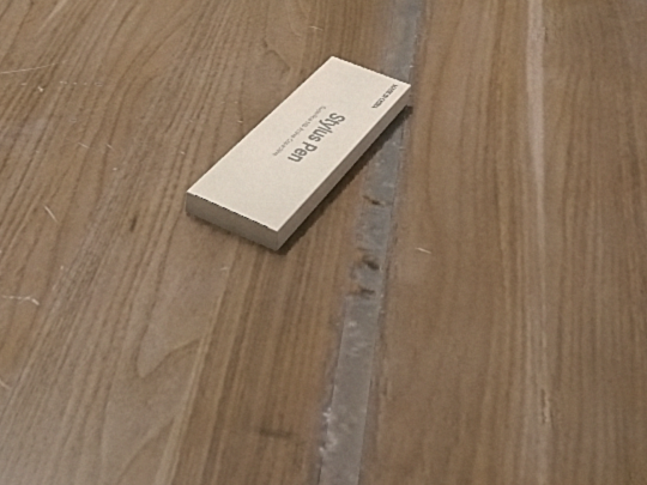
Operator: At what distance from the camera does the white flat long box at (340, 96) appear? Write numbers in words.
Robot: Eighty-one centimetres.
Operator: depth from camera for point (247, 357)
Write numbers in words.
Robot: Sixty-three centimetres.
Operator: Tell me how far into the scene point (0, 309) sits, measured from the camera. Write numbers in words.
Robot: Sixty-four centimetres.
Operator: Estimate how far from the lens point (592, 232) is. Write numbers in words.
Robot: Seventy-five centimetres.
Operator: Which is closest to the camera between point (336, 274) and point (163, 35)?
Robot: Point (336, 274).
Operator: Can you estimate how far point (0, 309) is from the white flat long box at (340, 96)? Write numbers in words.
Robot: Twenty-eight centimetres.
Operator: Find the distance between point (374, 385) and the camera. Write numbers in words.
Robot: Sixty-three centimetres.
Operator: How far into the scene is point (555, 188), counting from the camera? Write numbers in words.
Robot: Seventy-nine centimetres.
